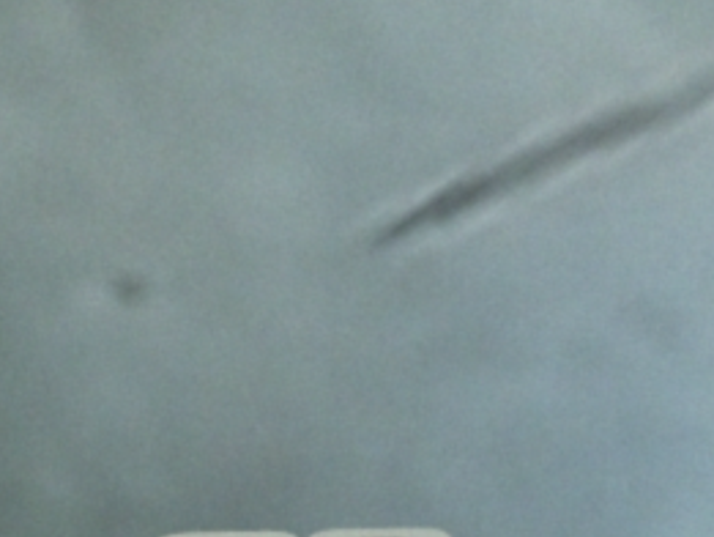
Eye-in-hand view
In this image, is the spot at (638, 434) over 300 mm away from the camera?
no
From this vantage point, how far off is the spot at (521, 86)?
154 mm
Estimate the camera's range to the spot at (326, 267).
155 mm
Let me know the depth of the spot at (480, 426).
157 mm
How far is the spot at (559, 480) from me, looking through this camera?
158 mm
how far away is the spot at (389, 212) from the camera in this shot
155 mm
